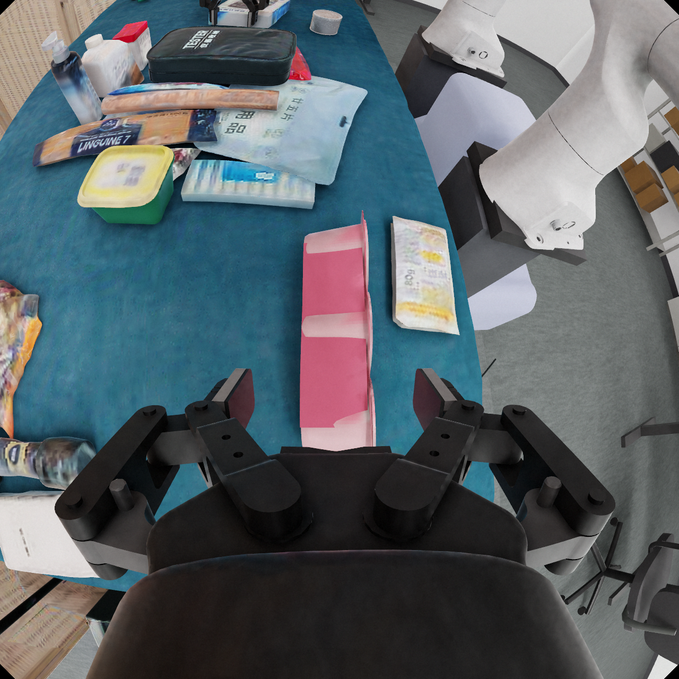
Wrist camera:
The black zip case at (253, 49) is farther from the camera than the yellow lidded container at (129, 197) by 7.9 cm.
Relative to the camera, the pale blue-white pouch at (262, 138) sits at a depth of 31.7 cm.
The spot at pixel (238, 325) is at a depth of 28.1 cm.
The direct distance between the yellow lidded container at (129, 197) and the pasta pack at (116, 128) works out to 17.0 cm.
